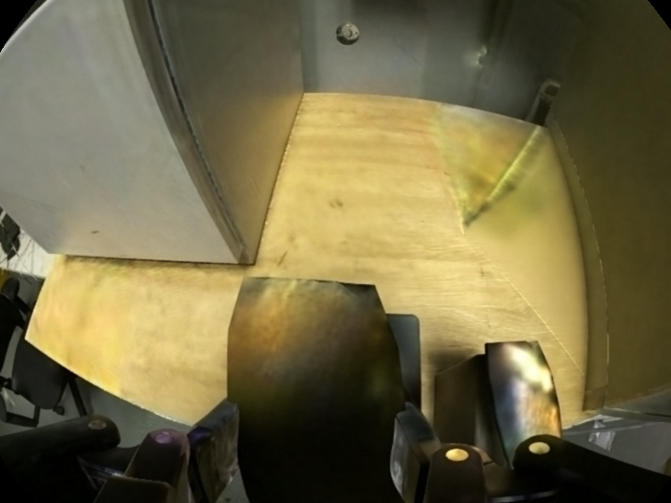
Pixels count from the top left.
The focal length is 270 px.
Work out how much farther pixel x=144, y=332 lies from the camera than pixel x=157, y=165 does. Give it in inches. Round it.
4
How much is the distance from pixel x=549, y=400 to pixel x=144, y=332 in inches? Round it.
15
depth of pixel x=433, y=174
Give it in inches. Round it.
15
